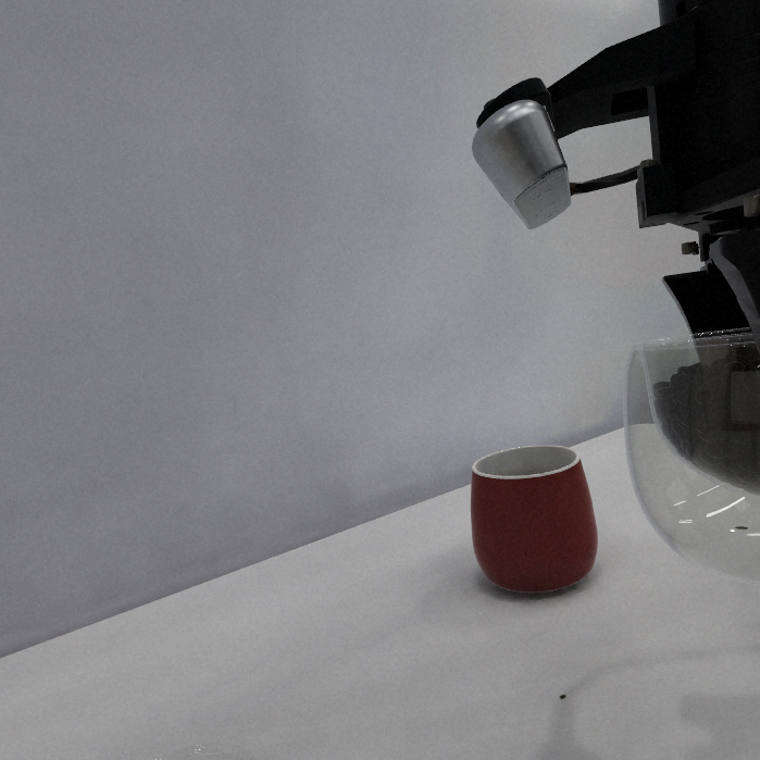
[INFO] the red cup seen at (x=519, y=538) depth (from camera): 44.8cm
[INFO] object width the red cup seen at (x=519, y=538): 8.9cm
